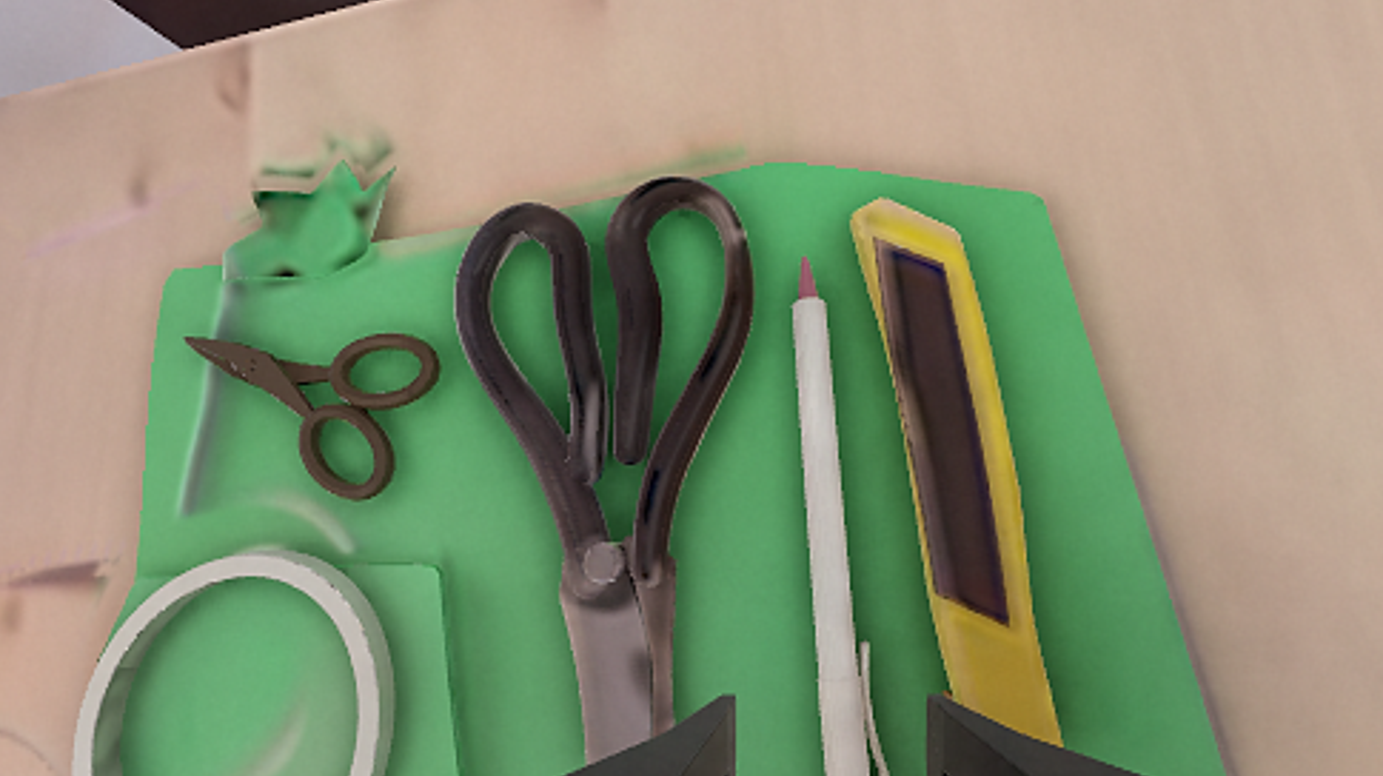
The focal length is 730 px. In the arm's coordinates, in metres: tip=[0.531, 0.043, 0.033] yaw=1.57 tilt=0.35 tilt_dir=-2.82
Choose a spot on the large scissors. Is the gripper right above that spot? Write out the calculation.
Large scissors: at (623, 691)
Going straight down, the gripper lands at: (841, 684)
Offset right in the picture ≈ -0.055 m
Offset up in the picture ≈ -0.003 m
Picture right, in the arm's axes = (cos(yaw), sin(yaw)) = (cos(1.57), sin(1.57)) = (0.001, 1.000)
Picture up, in the arm's axes = (-sin(yaw), cos(yaw)) = (-1.000, 0.001)
Move = offset right · picture right + offset up · picture up = -0.055 · (0.001, 1.000) + (-0.003) · (-1.000, 0.001) = (0.003, -0.055) m
New position = tip + move = (0.531, 0.043) + (0.003, -0.055) = (0.534, -0.012) m
Length of the move = √(0.003² + (-0.055)²) = 0.055 m
Lined up (within 0.02 m)? 0.055 ≥ 0.02, so no
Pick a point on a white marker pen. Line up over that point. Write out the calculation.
White marker pen: at (805, 312)
Going straight down, the gripper lands at: (841, 684)
Offset right in the picture ≈ -0.009 m
Offset up in the picture ≈ 0.094 m
Picture right, in the arm's axes = (cos(yaw), sin(yaw)) = (cos(1.57), sin(1.57)) = (0.001, 1.000)
Picture up, in the arm's axes = (-sin(yaw), cos(yaw)) = (-1.000, 0.001)
Move = offset right · picture right + offset up · picture up = -0.009 · (0.001, 1.000) + 0.094 · (-1.000, 0.001) = (-0.094, -0.009) m
New position = tip + move = (0.531, 0.043) + (-0.094, -0.009) = (0.437, 0.034) m
Length of the move = √((-0.094)² + (-0.009)²) = 0.094 m
Lined up before moving (within 0.02 m)? 0.094 ≥ 0.02, so no
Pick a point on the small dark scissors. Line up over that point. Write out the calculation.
Small dark scissors: at (238, 360)
Going straight down, the gripper lands at: (841, 684)
Offset right in the picture ≈ -0.181 m
Offset up in the picture ≈ 0.085 m
Picture right, in the arm's axes = (cos(yaw), sin(yaw)) = (cos(1.57), sin(1.57)) = (0.001, 1.000)
Picture up, in the arm's axes = (-sin(yaw), cos(yaw)) = (-1.000, 0.001)
Move = offset right · picture right + offset up · picture up = -0.181 · (0.001, 1.000) + 0.085 · (-1.000, 0.001) = (-0.085, -0.181) m
New position = tip + move = (0.531, 0.043) + (-0.085, -0.181) = (0.446, -0.138) m
Length of the move = √((-0.085)² + (-0.181)²) = 0.200 m
Lined up before moving (within 0.02 m)? 0.200 ≥ 0.02, so no
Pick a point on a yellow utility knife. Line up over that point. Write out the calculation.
Yellow utility knife: at (956, 557)
Going straight down, the gripper lands at: (841, 684)
Offset right in the picture ≈ 0.028 m
Offset up in the picture ≈ 0.030 m
Picture right, in the arm's axes = (cos(yaw), sin(yaw)) = (cos(1.57), sin(1.57)) = (0.001, 1.000)
Picture up, in the arm's axes = (-sin(yaw), cos(yaw)) = (-1.000, 0.001)
Move = offset right · picture right + offset up · picture up = 0.028 · (0.001, 1.000) + 0.030 · (-1.000, 0.001) = (-0.030, 0.028) m
New position = tip + move = (0.531, 0.043) + (-0.030, 0.028) = (0.501, 0.071) m
Length of the move = √((-0.030)² + 0.028²) = 0.041 m
Lined up before moving (within 0.02 m)? 0.041 ≥ 0.02, so no
